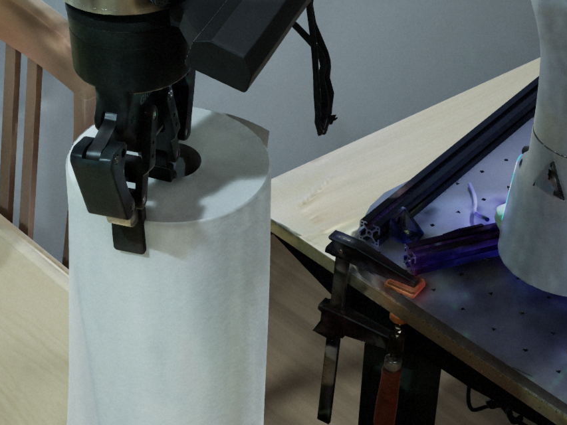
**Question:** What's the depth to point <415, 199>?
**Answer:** 1.55 m

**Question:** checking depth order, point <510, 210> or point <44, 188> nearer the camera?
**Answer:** point <510, 210>

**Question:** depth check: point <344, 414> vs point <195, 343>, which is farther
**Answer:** point <344, 414>

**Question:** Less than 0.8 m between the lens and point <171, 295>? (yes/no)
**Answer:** no

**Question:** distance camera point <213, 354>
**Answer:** 1.01 m

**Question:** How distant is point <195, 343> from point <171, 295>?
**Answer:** 0.05 m

